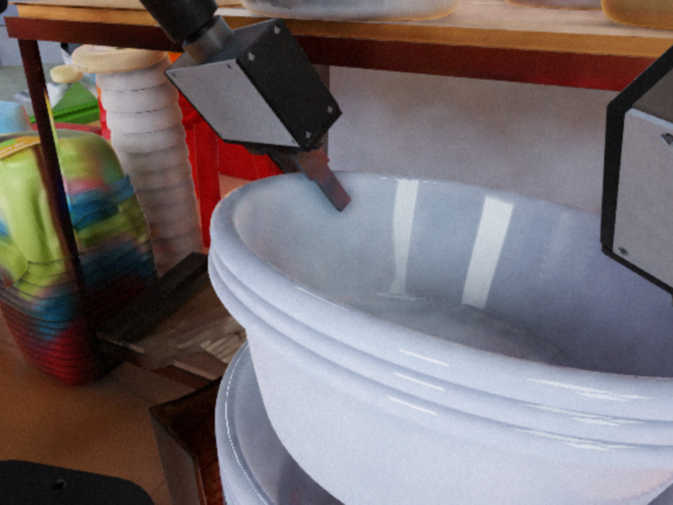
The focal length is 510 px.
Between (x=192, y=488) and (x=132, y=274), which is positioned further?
(x=132, y=274)

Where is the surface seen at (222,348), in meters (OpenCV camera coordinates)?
(-0.222, 0.187, 0.971)

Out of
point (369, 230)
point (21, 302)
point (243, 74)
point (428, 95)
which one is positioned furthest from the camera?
point (428, 95)

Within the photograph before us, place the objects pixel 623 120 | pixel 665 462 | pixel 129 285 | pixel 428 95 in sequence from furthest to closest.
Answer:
pixel 428 95 → pixel 129 285 → pixel 665 462 → pixel 623 120

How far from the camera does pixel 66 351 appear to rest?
3.280 feet

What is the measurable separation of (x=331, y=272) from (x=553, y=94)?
123.4 centimetres

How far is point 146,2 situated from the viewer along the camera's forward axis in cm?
34.3

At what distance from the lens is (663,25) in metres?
0.51

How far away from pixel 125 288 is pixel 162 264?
306 millimetres

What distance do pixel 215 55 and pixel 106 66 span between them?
2.781 ft

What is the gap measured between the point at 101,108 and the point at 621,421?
1.66m

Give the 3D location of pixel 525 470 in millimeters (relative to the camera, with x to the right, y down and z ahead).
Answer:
(82, 95, 224)

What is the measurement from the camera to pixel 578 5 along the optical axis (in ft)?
2.84

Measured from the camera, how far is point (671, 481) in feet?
0.85

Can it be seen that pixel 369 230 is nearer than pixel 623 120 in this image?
No

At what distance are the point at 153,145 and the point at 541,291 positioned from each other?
1.00 meters

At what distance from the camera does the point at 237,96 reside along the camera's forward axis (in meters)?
0.37

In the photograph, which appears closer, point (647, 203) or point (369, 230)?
point (647, 203)

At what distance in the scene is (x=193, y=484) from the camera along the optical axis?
16.16 inches

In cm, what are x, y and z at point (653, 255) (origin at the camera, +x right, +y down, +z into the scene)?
(11.3, 0.1, 18.6)

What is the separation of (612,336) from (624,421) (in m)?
0.26

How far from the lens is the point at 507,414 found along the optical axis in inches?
7.55

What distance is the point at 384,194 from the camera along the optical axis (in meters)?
0.51
